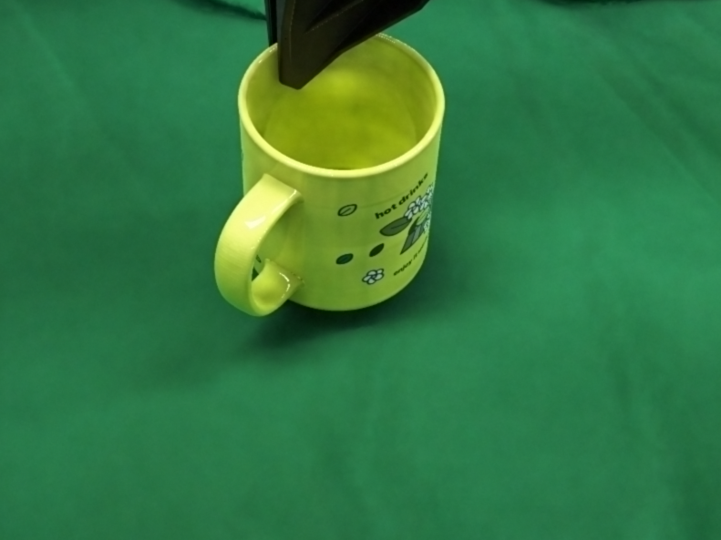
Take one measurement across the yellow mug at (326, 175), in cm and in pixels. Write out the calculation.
Physical span ≈ 8.2 cm
Endpoints: (242, 165), (433, 189)
Span in pixels = sqrt((433 - 242)^2 + (189 - 165)^2) = 193 px
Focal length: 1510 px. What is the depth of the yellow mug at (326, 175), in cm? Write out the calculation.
Depth = focal length * physical span / span in pixels = 1510 * 8.2 / 193 = 64.2 cm
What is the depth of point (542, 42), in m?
0.822
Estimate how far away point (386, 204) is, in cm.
62.3
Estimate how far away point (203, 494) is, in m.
0.620
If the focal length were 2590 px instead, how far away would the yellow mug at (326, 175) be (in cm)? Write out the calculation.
Depth = focal length * physical span / span in pixels = 2590 * 8.2 / 193 = 110.0 cm
